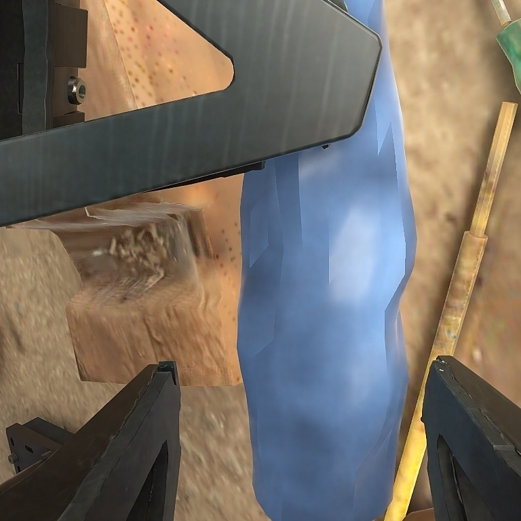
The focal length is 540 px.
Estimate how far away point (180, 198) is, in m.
0.24
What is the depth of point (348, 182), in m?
0.07
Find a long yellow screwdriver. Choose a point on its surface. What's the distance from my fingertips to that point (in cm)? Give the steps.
Where the fingertips would meet: pixel (299, 386), depth ~ 10.2 cm
Long yellow screwdriver: pixel (453, 318), depth ~ 28.2 cm
Ahead = object depth - fingertip depth = 28.2 - 10.2 = 18.0 cm
Right of the fingertips ~ 9.3 cm
Down from the fingertips ~ 0.7 cm
Straight-line distance = sqrt(ahead**2 + right**2 + down**2) = sqrt(18.0**2 + 9.3**2 + 0.7**2) = 20.3 cm
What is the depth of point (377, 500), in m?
0.09
